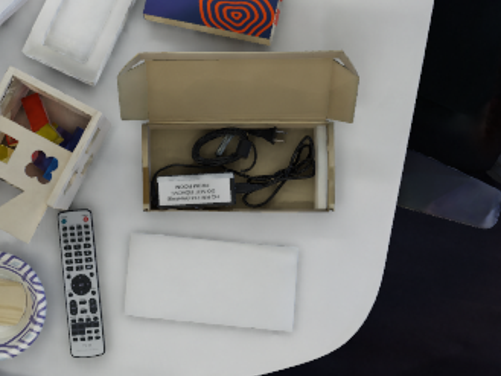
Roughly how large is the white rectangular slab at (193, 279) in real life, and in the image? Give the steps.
Real size ≈ 23.5 cm
Endpoints: (126, 274), (295, 289)
Size in the image = √((295 - 126)² + (289 - 274)²) = 170 px
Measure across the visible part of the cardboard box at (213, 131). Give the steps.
Real size ≈ 26.3 cm
Endpoints: (141, 133), (334, 130)
Size in the image = √((334 - 141)² + (133 - 130)²) = 193 px
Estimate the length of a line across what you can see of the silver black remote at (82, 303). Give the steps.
Real size ≈ 20.5 cm
Endpoints: (74, 210), (88, 357)
Size in the image = √((88 - 74)² + (357 - 210)²) = 148 px
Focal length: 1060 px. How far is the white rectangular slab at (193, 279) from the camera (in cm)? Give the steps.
Distance = focal length × real size / size in the image = 1060 × 23.5 / 170 = 146.5 cm
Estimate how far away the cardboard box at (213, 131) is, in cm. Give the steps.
Distance = focal length × real size / size in the image = 1060 × 26.3 / 193 = 144.4 cm
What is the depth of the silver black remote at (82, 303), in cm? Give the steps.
Distance = focal length × real size / size in the image = 1060 × 20.5 / 148 = 146.8 cm
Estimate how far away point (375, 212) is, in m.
1.47
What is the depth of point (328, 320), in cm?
146.0
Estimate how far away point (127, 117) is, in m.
1.45
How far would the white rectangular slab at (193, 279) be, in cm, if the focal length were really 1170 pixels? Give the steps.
Distance = focal length × real size / size in the image = 1170 × 23.5 / 170 = 161.7 cm
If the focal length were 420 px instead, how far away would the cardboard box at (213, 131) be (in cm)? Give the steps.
Distance = focal length × real size / size in the image = 420 × 26.3 / 193 = 57.2 cm
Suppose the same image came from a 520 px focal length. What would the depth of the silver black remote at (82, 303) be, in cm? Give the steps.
Distance = focal length × real size / size in the image = 520 × 20.5 / 148 = 72.0 cm
